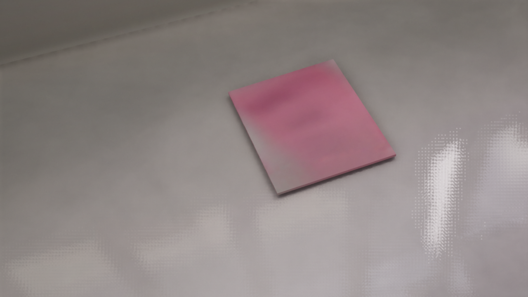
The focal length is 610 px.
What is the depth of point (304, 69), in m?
0.238
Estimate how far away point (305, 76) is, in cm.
23.6
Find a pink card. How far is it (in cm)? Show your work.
Position in the image: (300, 147)
Opposite edges: (252, 143), (364, 106)
Size in pixels = sqrt((364 - 252)^2 + (143 - 106)^2) = 118 px
True size ≈ 4.3 cm
Distance = focal length * true size / size in pixels = 610 * 4.3 / 118 = 22.2 cm
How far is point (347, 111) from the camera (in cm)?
22.4
